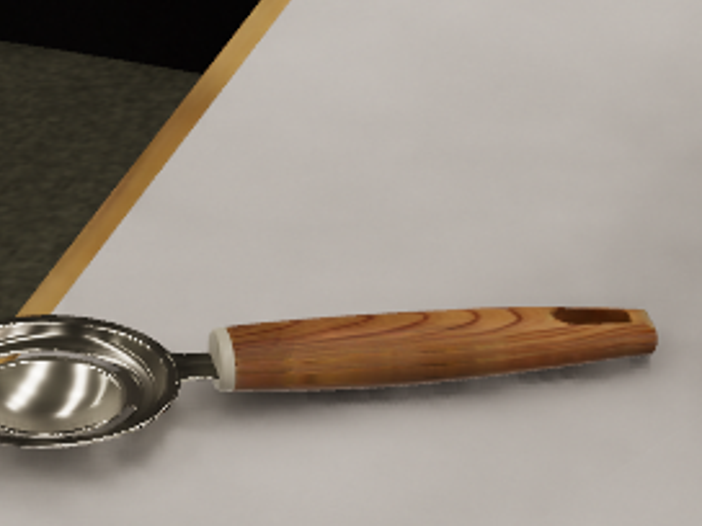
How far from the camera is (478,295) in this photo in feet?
4.704

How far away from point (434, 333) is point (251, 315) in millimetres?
71

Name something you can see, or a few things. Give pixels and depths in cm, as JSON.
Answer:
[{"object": "egg separator", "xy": [19, 400], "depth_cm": 137.5}]

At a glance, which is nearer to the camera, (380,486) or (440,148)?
(380,486)

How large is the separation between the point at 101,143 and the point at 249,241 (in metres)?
1.476

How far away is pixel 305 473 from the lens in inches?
52.87

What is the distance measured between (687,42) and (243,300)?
0.719 ft

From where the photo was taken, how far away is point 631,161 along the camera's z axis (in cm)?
151.0

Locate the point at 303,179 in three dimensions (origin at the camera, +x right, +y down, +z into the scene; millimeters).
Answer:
(-14, -25, 1504)

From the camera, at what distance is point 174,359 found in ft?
4.505

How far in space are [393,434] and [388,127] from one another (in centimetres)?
19.4

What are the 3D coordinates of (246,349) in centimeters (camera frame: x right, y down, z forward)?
(-2.8, 2.3, 136.5)

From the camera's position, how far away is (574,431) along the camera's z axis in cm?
136.0

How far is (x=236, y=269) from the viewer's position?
4.761ft

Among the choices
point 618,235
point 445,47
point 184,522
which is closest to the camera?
point 184,522

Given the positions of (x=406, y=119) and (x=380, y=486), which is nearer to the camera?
(x=380, y=486)

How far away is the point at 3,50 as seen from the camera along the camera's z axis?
305.8cm

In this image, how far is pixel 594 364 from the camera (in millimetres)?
1395
